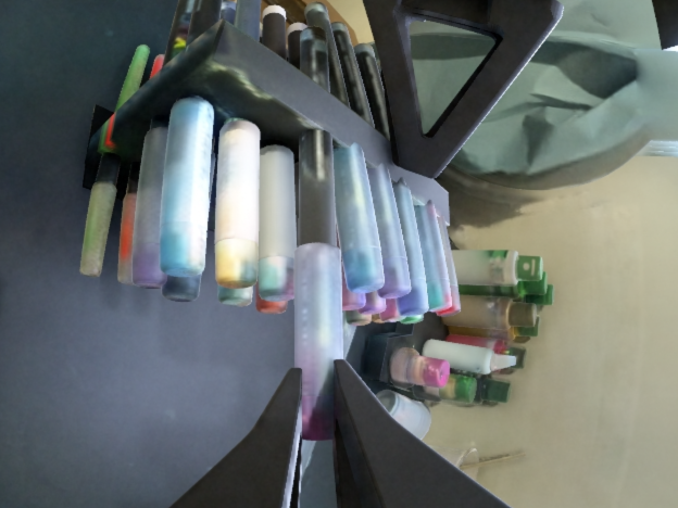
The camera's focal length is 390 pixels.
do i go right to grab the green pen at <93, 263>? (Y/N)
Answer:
N
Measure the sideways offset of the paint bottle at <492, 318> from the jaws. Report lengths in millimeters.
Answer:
Maybe 190 mm to the right.
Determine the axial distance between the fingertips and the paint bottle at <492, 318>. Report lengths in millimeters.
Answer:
230 mm.
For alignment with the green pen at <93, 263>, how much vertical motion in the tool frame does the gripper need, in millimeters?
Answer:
You need 10 mm up.
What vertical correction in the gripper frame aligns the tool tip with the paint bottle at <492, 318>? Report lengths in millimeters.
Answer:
Move the gripper 142 mm down.
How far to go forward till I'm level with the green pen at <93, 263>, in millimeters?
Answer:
Still 50 mm.
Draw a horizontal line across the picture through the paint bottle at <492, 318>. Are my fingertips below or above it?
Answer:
In the picture, the fingertips are below the paint bottle at <492, 318>.
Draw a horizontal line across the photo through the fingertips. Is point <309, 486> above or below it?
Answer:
Point <309, 486> appears below the fingertips in the photo.
